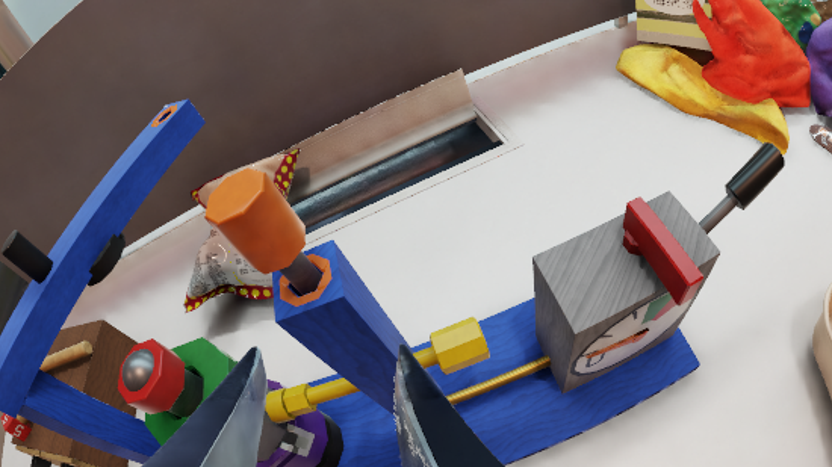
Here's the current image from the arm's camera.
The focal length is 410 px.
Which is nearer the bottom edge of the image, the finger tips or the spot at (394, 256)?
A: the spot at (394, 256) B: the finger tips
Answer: B
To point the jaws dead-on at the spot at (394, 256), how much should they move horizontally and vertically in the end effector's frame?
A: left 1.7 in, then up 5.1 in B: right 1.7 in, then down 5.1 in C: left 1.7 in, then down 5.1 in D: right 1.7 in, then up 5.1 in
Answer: B
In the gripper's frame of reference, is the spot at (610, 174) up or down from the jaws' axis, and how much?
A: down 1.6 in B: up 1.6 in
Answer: A
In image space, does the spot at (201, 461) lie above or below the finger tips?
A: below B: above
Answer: A
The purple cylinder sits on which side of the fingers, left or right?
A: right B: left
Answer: B
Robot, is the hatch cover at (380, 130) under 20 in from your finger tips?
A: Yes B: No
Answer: A
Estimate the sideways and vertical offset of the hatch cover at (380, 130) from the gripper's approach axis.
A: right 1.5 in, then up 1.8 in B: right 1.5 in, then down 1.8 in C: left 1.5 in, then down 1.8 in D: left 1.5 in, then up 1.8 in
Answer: B
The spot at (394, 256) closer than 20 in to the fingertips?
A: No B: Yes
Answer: B
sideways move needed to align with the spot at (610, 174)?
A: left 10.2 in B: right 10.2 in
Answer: B
